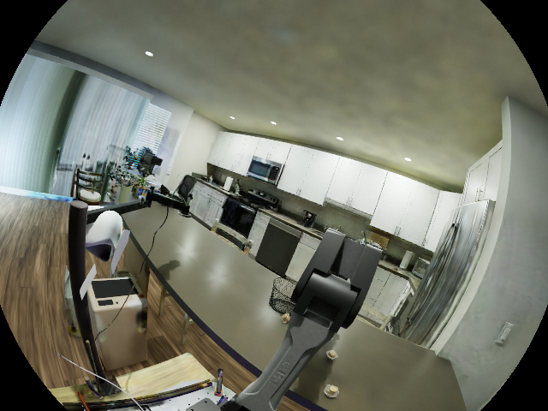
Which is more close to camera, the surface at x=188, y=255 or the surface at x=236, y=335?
surface at x=236, y=335
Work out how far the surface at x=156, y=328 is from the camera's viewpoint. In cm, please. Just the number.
123.8
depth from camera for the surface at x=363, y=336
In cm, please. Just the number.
71.6
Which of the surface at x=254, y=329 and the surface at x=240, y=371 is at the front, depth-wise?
surface at x=254, y=329
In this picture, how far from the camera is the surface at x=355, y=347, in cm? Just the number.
63.1
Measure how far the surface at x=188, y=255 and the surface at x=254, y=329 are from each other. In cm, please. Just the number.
53.6
